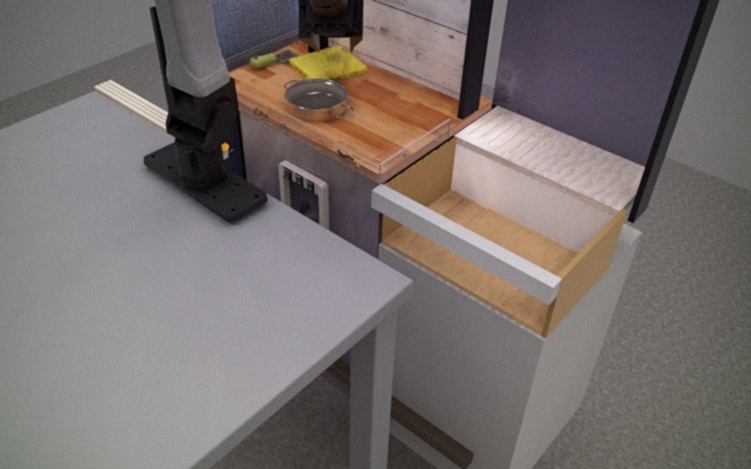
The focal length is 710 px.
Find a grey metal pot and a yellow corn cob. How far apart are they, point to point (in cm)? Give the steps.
Grey metal pot: at (321, 105), depth ≈ 118.1 cm
Yellow corn cob: at (335, 70), depth ≈ 121.9 cm
Gap in the image plane ≈ 7.0 cm
Depth gap = 121.9 - 118.1 = 3.8 cm
Straight-line distance = sqrt(gap in the image plane^2 + depth gap^2) = sqrt(7.0^2 + 3.8^2) = 8.0 cm
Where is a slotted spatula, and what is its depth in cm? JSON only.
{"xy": [261, 62], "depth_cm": 126.7}
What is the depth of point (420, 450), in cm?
135.6
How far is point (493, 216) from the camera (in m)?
1.173
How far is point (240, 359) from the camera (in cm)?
77.3
